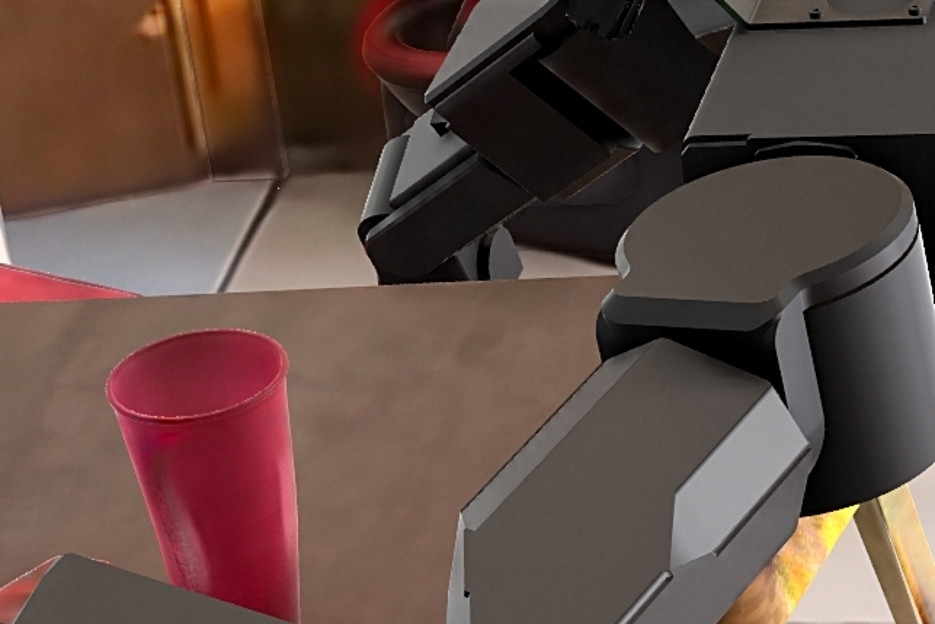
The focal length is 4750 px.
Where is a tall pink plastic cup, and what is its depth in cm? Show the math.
Position in the image: (185, 418)
Edges: (139, 484), (294, 474)
Size in pixels = √((294 - 139)² + (484 - 474)²) = 155 px
Physical size ≈ 7.5 cm
Depth = focal length × physical size / size in pixels = 4750 × 7.5 / 155 = 229.8 cm
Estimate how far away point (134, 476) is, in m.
2.54
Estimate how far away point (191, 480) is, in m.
2.25
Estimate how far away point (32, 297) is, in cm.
316.6
